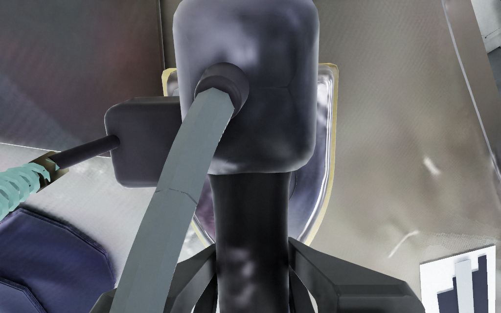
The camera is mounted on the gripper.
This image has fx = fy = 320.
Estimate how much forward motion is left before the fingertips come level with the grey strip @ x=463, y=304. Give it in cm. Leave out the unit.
18.0

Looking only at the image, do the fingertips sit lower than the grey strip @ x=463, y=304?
no

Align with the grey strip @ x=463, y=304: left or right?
right

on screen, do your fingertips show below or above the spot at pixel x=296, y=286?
above

